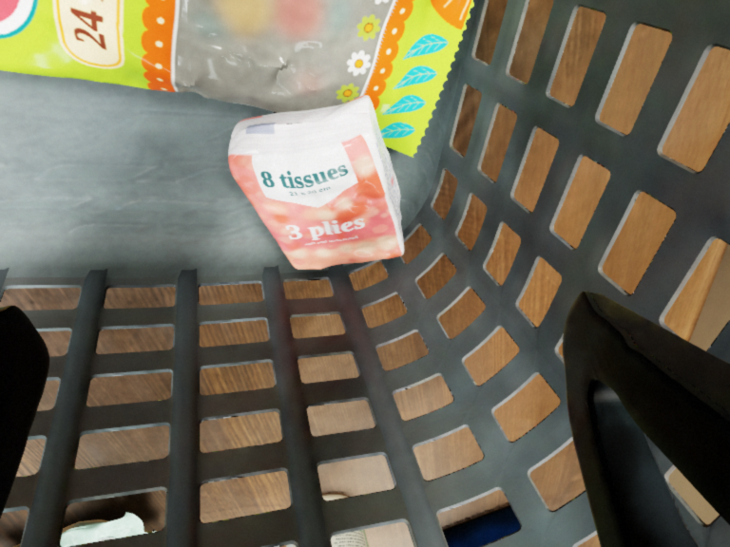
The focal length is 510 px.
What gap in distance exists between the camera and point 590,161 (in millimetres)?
295

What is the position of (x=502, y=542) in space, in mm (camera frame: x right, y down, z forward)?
(40, 79, 148)

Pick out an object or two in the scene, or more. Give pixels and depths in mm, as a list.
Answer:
- plastic basket [75, 219]: 213 mm

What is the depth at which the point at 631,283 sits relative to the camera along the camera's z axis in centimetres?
37.0

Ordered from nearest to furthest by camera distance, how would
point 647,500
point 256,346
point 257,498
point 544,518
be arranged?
1. point 647,500
2. point 544,518
3. point 256,346
4. point 257,498

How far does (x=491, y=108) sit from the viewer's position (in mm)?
183

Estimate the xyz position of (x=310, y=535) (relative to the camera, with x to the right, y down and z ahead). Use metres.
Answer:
(-0.016, 0.076, 0.147)

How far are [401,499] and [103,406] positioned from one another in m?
0.103

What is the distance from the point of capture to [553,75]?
15.4cm

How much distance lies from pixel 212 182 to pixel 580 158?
147 millimetres

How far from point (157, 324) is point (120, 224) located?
5.2cm

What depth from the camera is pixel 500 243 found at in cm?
31.5

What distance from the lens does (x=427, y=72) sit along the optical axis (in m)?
0.186

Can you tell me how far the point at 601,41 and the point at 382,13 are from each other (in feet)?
0.222

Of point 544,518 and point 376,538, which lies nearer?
point 544,518

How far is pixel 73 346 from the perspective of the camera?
0.184 metres

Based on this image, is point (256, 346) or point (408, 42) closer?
point (408, 42)

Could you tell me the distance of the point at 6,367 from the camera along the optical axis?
8.5 centimetres
